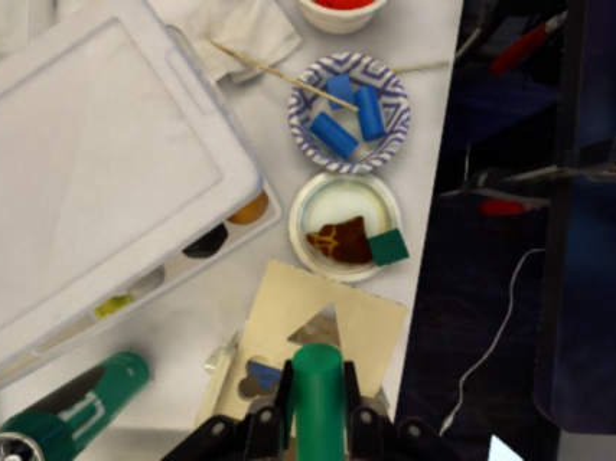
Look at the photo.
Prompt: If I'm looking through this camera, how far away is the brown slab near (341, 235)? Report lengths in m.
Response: I'd say 0.297 m.

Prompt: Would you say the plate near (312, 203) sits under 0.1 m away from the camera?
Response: No

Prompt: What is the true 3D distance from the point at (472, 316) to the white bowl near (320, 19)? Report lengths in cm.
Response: My estimate is 129.0 cm.

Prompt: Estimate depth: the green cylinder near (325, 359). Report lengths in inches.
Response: Around 5.1 in.

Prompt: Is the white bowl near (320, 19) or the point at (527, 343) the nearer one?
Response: It looks like the white bowl near (320, 19) is nearer.

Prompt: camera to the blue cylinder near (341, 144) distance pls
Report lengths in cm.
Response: Around 28.0 cm.

